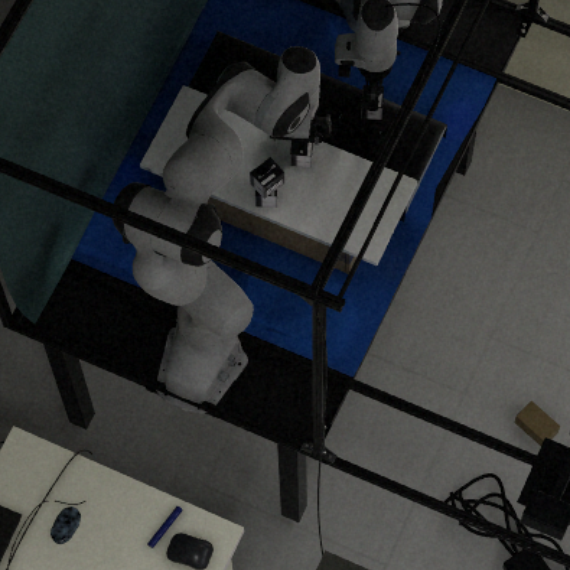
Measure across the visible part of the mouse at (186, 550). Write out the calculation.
True size ≈ 9.6 cm
Endpoints: (168, 544), (210, 558)
Size in the image = √((210 - 168)² + (558 - 544)²) = 44 px
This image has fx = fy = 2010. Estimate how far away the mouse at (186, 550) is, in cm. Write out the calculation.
Distance from the camera = focal length × true size / size in the image = 2010 × 9.6 / 44 = 438.5 cm
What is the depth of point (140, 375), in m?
4.375
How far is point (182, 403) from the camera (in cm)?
435.8
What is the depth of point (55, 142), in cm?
418.2
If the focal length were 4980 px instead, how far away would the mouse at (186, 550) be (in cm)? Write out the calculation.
Distance from the camera = focal length × true size / size in the image = 4980 × 9.6 / 44 = 1086.5 cm
